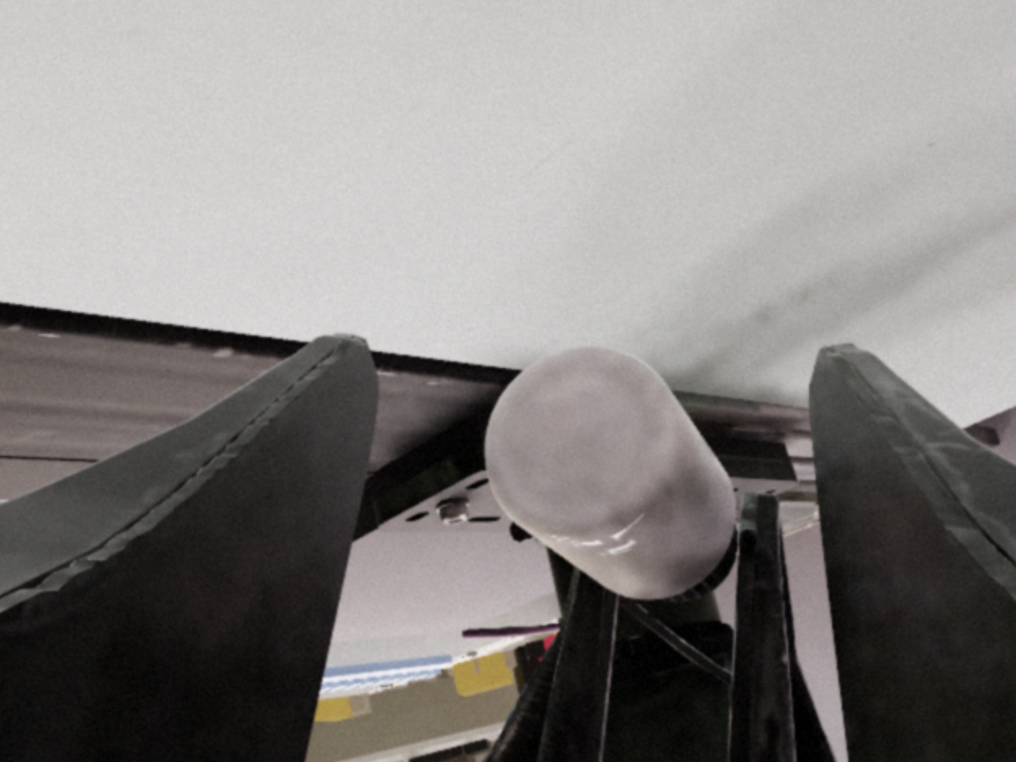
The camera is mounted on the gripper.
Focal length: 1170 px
Q: What's the small white oil bottle at (x=572, y=469)'s width? Measure in millimetres.
A: 19mm.
